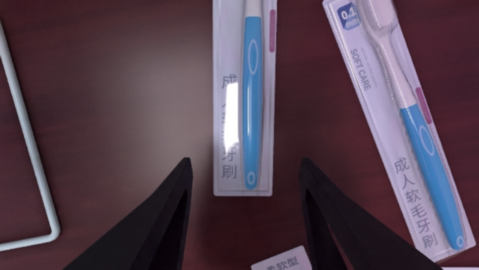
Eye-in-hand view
> How far laterally do the gripper fingers have to travel to be aligned with the white wire rack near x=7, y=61? Tell me briefly.
0.15 meters left, roughly.
> Measured only along the gripper's pointing direction, how far away from the fingertips is the blue toothbrush packet near x=257, y=28? Tell me briefly.
Around 0.07 meters forward.
> Is the arm lined up on the blue toothbrush packet near x=257, y=28, give or take 0.02 meters?
No.
> What's the horizontal offset of the surface at x=379, y=208 from the tool tip in this view? Tell me briefly.
0.09 meters right.
> Gripper needs to go left or right to reach the surface at x=171, y=0? Answer in a sentence.
That's left.
